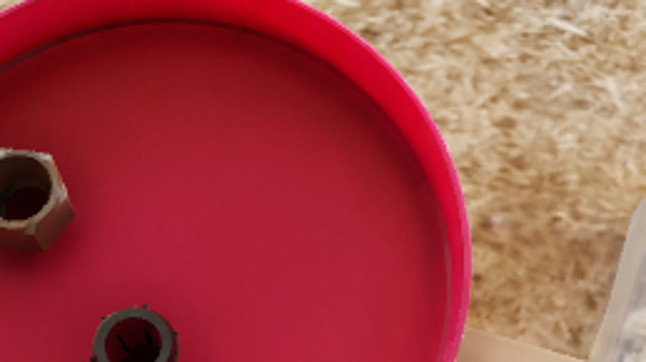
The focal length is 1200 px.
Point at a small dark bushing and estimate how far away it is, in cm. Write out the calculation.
Pixel: (115, 340)
Endpoints: (92, 352), (179, 352)
Size in the image = 179 − 92 = 87 px
Physical size ≈ 1.5 cm
Distance = focal length × physical size / size in the image = 1200 × 1.5 / 87 = 20.7 cm
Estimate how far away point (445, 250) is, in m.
0.238
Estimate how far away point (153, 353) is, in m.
0.233
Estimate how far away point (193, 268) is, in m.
0.238
